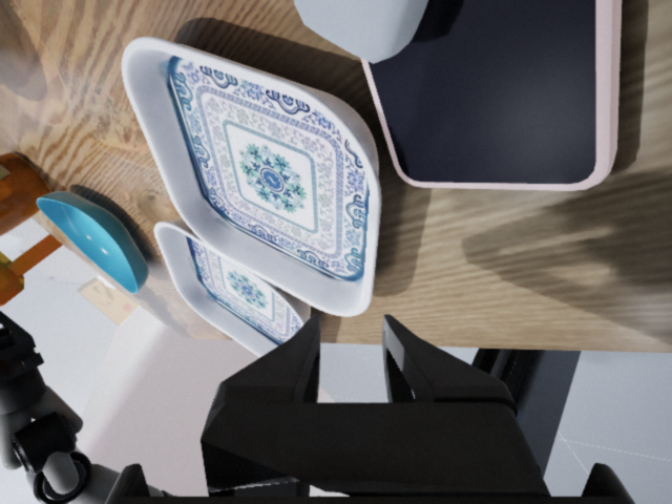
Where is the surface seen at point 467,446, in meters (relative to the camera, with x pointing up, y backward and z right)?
(-0.040, -0.088, 0.027)

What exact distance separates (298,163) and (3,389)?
0.513 metres

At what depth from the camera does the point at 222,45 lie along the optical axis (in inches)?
7.75

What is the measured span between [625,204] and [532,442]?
20.87 inches

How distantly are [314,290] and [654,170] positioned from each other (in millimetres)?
184

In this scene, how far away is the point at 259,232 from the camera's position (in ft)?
0.933

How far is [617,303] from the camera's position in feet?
0.565

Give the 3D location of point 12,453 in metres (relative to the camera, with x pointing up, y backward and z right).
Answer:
(-0.235, -0.500, -0.378)

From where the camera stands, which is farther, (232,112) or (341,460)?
(232,112)

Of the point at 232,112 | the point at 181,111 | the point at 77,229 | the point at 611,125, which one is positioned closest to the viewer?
the point at 611,125

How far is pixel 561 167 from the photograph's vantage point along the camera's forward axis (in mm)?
135

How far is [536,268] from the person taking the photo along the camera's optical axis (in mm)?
183

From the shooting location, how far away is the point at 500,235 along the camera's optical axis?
7.16 inches

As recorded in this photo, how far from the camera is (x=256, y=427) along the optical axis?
0.094m

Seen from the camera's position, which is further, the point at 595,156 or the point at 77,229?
the point at 77,229

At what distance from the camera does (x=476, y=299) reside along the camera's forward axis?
219 mm

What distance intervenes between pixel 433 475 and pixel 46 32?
33.4cm
